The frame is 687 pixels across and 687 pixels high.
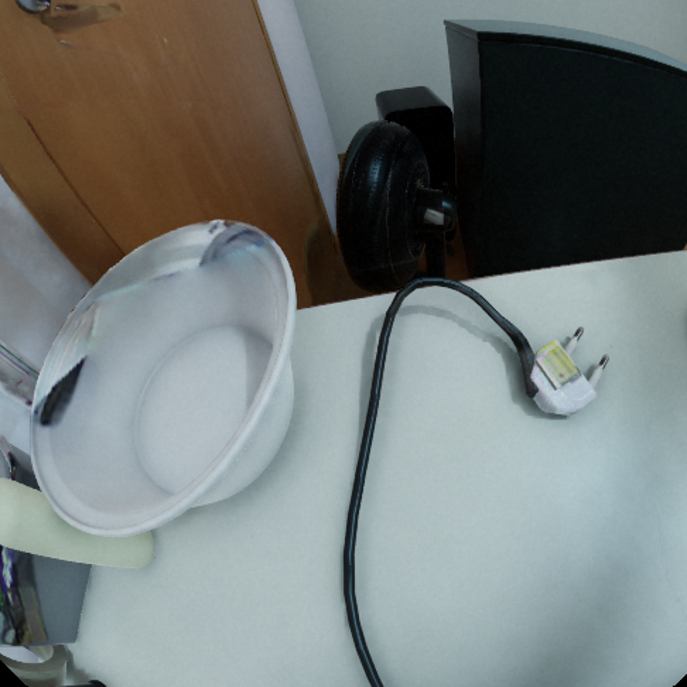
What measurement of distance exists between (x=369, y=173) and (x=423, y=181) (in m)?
0.24

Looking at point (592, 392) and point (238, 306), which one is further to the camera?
point (238, 306)

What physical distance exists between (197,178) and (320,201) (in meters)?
0.80

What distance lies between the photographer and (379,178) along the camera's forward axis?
1.919 feet

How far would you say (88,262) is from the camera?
0.718 feet

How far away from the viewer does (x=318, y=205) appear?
1.11 m

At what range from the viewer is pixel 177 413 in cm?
16.1

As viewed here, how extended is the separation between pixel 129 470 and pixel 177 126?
0.42m

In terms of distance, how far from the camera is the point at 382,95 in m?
0.95

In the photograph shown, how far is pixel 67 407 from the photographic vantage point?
0.12 meters

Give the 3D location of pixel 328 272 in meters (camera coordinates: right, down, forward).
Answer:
(-0.053, -0.253, 1.161)

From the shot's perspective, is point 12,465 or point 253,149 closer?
point 12,465

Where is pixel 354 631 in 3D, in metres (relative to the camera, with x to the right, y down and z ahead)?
(0.003, 0.105, 0.090)

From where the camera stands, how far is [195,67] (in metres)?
0.35

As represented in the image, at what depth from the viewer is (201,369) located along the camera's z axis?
0.17 m

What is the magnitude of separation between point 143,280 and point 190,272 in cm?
2.9

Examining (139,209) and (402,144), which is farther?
(402,144)
